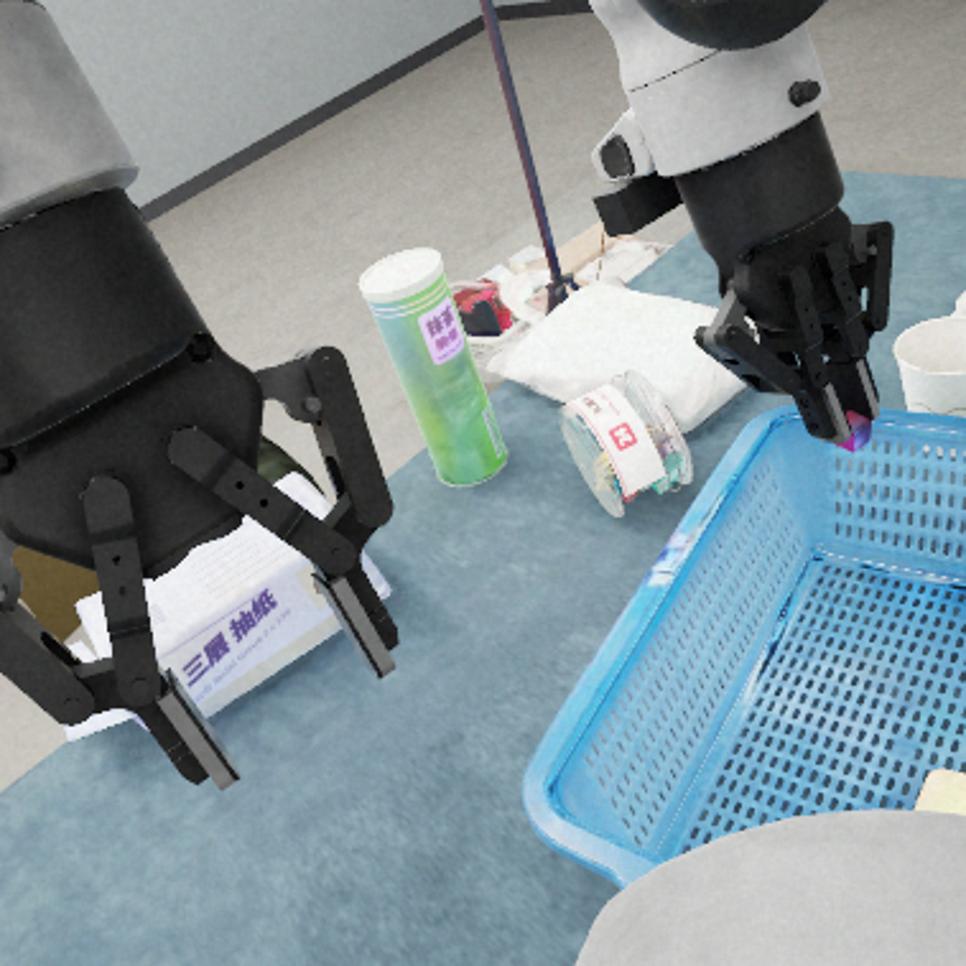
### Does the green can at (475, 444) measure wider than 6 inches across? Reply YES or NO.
NO

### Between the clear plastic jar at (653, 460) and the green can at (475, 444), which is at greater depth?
green can

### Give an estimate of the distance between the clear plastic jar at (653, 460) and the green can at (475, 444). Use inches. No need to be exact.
7

